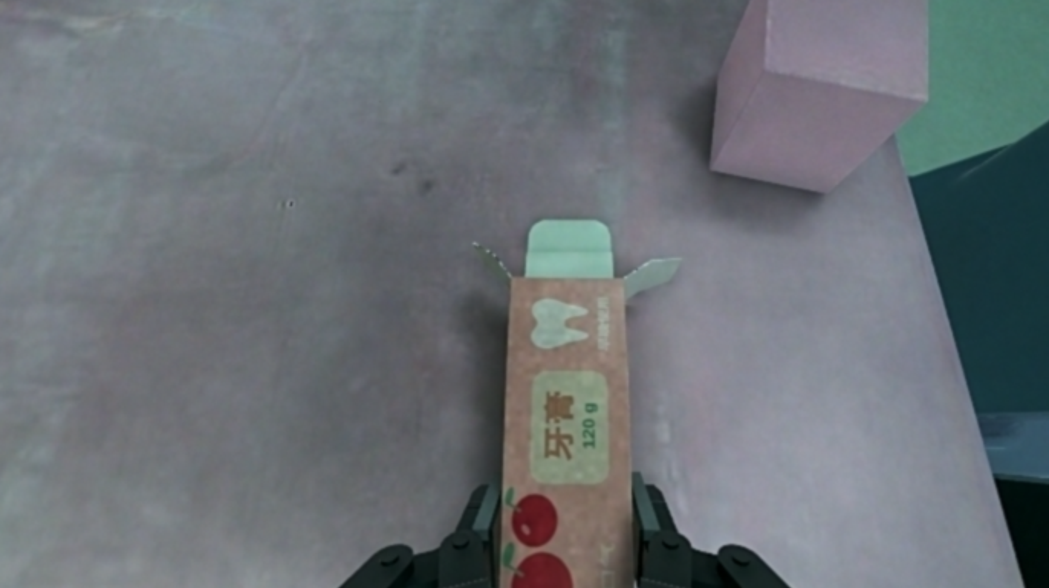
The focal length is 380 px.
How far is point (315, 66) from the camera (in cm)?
23.1
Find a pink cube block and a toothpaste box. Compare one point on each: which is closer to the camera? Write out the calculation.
Pink cube block: pixel (795, 66), depth ≈ 15.7 cm
Toothpaste box: pixel (551, 524), depth ≈ 13.0 cm
Compare the depths: 13.0 < 15.7
Closer to the camera: toothpaste box
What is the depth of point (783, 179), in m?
0.210
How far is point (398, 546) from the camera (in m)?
0.110
